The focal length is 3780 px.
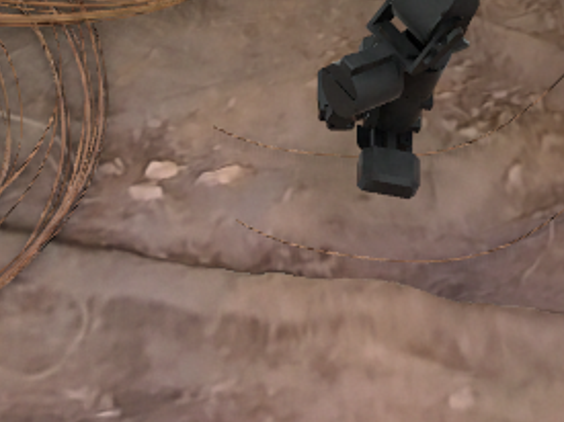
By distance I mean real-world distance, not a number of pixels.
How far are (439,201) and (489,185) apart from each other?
56 millimetres

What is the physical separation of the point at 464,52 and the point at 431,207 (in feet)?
0.645

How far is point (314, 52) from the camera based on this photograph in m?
4.089

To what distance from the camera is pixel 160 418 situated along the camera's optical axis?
3792 millimetres

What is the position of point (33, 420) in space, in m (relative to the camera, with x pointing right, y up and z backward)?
(-0.249, -0.211, -3.802)

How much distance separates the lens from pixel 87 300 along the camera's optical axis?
389.0cm

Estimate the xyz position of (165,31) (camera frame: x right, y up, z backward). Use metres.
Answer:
(-0.127, 0.195, -4.114)

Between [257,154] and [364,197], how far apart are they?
0.123 metres

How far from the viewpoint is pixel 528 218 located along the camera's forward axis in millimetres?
3970

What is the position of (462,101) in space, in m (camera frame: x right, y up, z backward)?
(0.192, 0.117, -4.029)

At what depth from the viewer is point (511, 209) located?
3980 millimetres

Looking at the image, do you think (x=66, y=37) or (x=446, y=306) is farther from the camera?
(x=66, y=37)

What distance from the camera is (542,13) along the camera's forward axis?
409.4 cm

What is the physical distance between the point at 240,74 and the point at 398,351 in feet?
1.359

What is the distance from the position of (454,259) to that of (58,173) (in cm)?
42.8

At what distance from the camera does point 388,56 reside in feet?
12.368

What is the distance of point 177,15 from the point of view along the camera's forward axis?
4.125 meters

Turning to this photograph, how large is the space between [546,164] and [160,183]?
0.408m

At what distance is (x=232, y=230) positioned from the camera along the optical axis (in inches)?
154.70
